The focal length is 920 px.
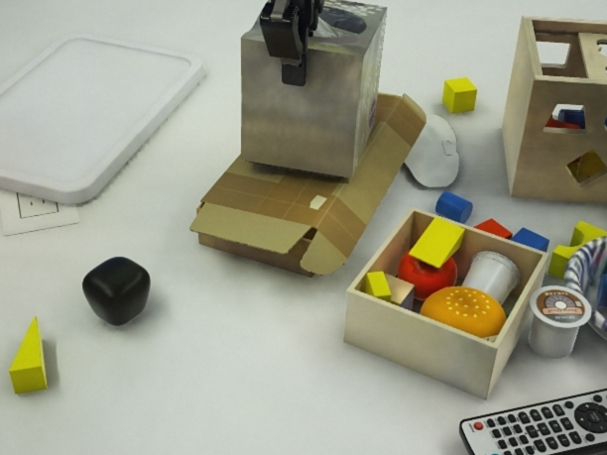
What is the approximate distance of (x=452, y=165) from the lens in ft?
3.28

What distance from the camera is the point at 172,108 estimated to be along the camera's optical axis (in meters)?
1.08

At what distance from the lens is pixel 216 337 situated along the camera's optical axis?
0.80m

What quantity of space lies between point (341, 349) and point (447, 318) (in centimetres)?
9.9

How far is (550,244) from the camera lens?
2.972 ft

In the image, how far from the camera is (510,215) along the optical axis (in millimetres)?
940

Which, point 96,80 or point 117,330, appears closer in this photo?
point 117,330

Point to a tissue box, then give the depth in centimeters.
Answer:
(299, 141), 86.5 centimeters

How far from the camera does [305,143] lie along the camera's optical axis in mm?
864

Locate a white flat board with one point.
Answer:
[110, 100]

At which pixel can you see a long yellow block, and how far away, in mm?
(434, 251), 798 mm

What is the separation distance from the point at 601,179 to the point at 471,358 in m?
0.31

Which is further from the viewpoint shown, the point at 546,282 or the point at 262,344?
the point at 546,282

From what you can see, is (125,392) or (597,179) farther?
(597,179)

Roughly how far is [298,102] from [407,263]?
0.18m

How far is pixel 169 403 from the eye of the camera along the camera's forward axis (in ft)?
2.43

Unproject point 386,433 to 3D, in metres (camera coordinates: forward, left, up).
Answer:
(0.721, -0.065, -0.162)

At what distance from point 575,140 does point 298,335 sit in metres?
0.35

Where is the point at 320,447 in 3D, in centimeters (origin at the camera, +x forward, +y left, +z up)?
(70.9, -1.3, -17.0)

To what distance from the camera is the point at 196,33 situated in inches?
48.78
